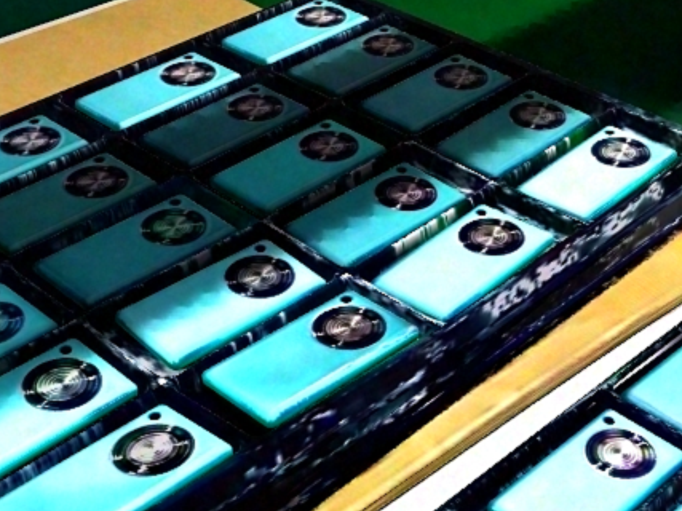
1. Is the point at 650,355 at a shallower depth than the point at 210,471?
No
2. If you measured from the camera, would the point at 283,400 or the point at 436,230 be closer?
point at 283,400
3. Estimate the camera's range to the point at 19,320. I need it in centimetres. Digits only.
66.5
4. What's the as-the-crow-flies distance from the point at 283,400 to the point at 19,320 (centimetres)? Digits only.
15.7
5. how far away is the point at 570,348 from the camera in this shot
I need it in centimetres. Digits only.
71.7
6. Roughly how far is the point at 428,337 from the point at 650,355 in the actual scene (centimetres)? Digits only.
15.5
